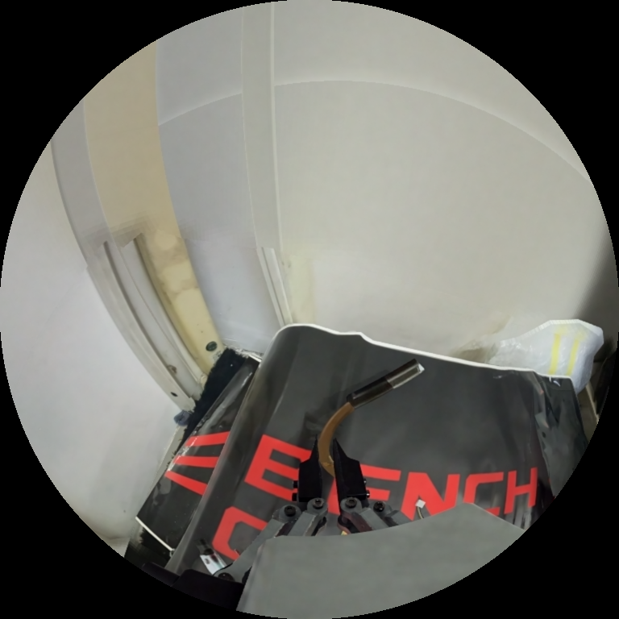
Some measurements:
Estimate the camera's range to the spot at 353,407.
It's 14.7 cm away.
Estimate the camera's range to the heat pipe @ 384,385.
It's 16.2 cm away.
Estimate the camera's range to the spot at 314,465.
It's 10.0 cm away.
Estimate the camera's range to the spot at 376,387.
It's 16.1 cm away.
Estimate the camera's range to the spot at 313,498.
It's 7.4 cm away.
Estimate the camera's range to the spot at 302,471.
It's 9.4 cm away.
